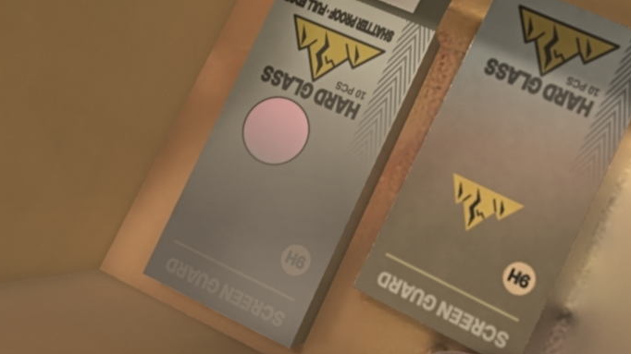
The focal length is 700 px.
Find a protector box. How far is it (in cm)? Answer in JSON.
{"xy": [474, 177], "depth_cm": 36.3}
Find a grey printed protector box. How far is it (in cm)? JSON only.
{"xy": [288, 140], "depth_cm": 38.0}
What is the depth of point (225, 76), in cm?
41.9
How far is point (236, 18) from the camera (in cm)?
42.4
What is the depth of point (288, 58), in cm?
38.7
